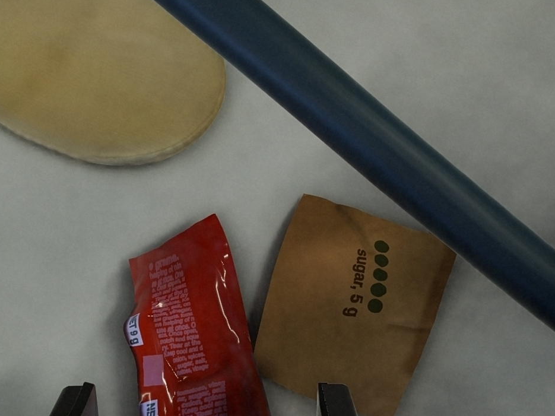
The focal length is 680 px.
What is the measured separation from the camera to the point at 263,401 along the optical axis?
0.574 feet

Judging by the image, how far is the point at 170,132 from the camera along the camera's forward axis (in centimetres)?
20.7

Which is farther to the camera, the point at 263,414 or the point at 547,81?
the point at 547,81

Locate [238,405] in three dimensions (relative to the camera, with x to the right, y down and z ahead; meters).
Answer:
(-0.010, 0.049, 0.170)

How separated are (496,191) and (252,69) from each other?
0.467 feet

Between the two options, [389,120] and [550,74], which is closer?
[389,120]

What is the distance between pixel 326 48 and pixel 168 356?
0.372ft

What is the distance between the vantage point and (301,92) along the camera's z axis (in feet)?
0.285

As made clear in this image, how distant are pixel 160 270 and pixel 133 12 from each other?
0.090 m

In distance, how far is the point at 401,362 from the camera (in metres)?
0.185

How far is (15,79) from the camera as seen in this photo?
8.46 inches

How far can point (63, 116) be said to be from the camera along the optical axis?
0.211 meters

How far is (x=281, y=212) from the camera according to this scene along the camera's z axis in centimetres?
20.5

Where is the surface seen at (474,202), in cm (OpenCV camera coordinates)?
(2.6, -0.1, 9.0)

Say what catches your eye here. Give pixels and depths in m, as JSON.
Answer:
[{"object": "wooden spoon", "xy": [138, 91], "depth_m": 0.215}, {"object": "red packet", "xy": [187, 381], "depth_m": 0.174}, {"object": "power cable", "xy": [304, 91], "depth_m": 0.087}]

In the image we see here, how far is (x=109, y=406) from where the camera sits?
0.599ft

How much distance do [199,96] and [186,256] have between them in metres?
0.054

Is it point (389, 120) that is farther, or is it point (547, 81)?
point (547, 81)
